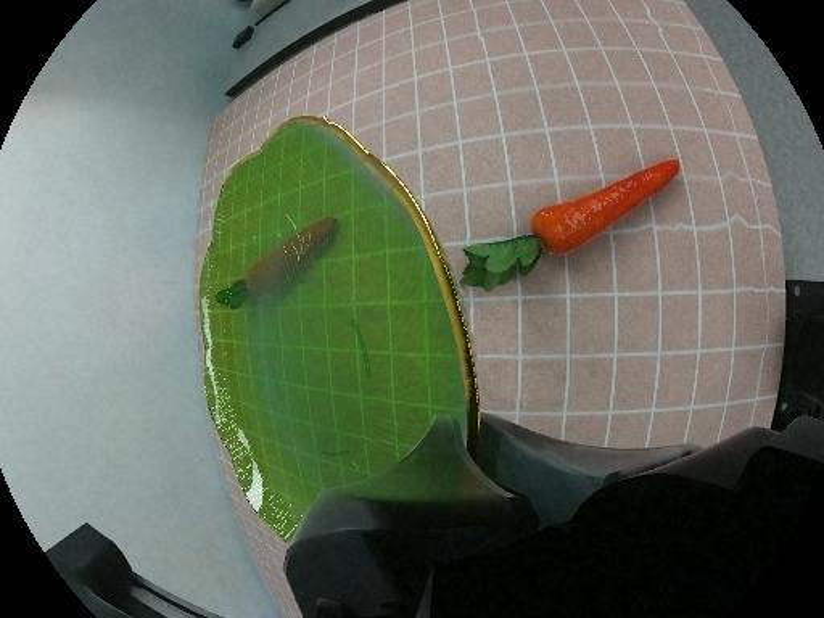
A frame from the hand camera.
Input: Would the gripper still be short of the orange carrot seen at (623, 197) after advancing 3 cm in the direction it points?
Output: Yes
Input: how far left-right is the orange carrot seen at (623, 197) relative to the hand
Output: 13.1 cm to the right
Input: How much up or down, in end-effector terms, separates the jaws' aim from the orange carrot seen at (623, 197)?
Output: 11.6 cm up
